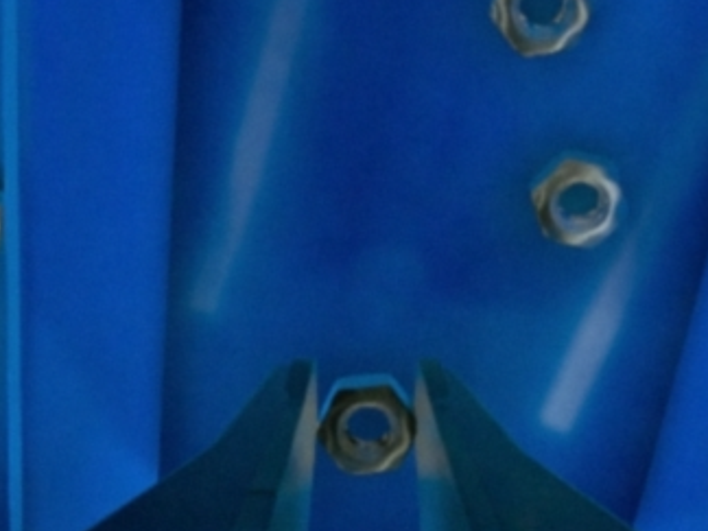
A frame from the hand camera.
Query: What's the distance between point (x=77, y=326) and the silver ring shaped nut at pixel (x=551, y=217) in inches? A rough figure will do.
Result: 3
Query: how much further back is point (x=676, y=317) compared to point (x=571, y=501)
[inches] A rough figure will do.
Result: 3
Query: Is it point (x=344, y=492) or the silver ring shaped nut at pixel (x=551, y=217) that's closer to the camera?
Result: silver ring shaped nut at pixel (x=551, y=217)
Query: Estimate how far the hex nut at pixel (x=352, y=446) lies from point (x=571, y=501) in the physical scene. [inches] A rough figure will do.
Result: 2
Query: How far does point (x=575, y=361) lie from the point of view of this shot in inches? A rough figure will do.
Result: 7
